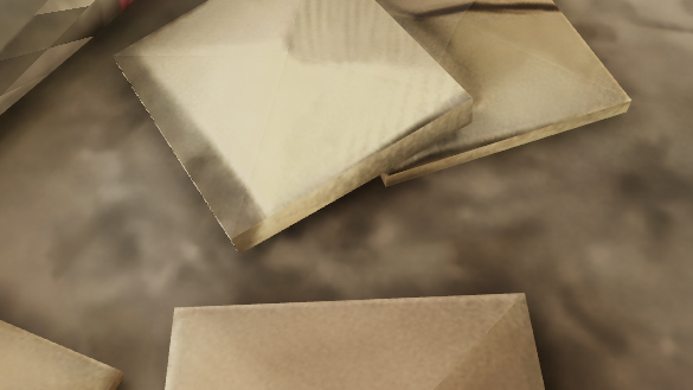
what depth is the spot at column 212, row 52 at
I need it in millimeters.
roughly 174 mm

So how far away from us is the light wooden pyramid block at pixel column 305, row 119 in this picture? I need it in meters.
roughly 0.159 m

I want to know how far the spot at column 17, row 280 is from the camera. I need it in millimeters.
roughly 151 mm

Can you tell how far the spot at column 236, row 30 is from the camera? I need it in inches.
roughly 7.0 in

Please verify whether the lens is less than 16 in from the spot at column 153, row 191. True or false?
true

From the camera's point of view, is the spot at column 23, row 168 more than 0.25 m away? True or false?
false

